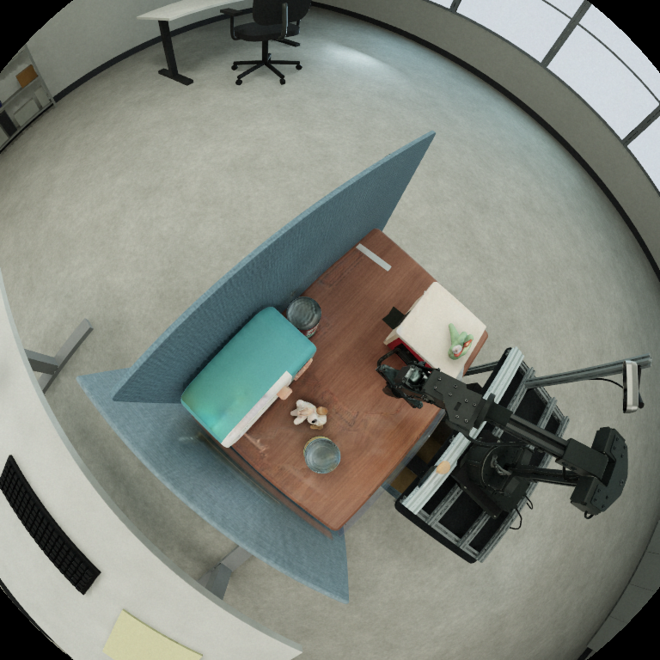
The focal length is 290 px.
Q1. distance from camera to the green plush toy @ 461,348? No need to be exact.
A1. Its depth is about 47 centimetres.

Q2. Looking at this photo, what's the depth of pixel 329,214? No need to be exact.
A2. That's 39 centimetres.

Q3. depth from camera for pixel 484,208
No need to be exact.
A3. The depth is 165 centimetres.

Q4. what depth is pixel 389,524 at
No need to be exact.
A4. Looks like 110 centimetres.

